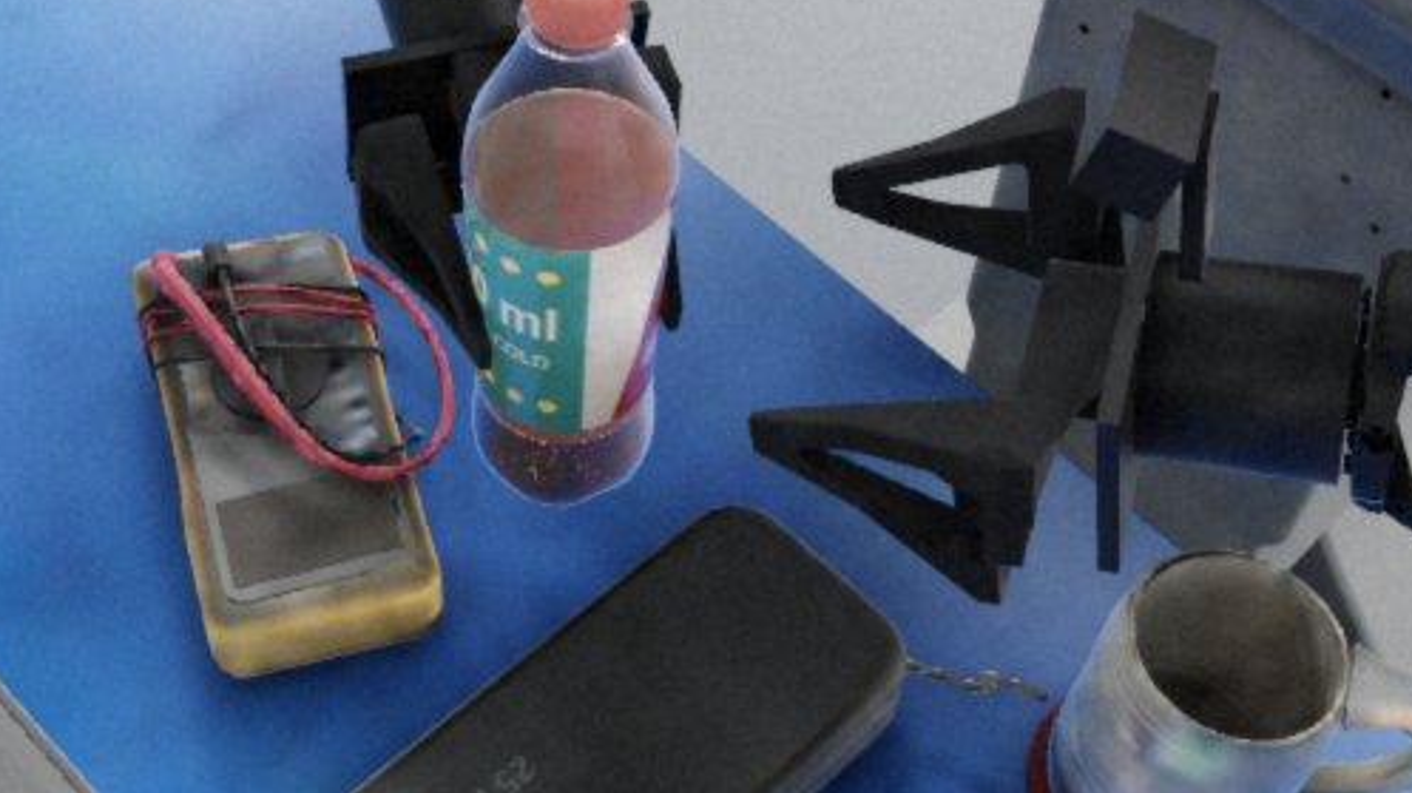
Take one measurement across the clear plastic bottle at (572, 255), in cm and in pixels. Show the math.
Actual span: about 5.9 cm
Opposite edges: (469, 255), (667, 255)
Apparent span = 667 - 469 = 198 px
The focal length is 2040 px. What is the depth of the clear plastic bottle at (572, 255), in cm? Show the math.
Distance from the camera = focal length * actual span / apparent span = 2040 * 5.9 / 198 = 60.8 cm
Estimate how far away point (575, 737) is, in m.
0.687
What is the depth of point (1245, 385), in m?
0.525
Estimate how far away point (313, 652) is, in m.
0.729
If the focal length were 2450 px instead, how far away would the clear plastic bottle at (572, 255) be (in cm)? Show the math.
Distance from the camera = focal length * actual span / apparent span = 2450 * 5.9 / 198 = 73.0 cm
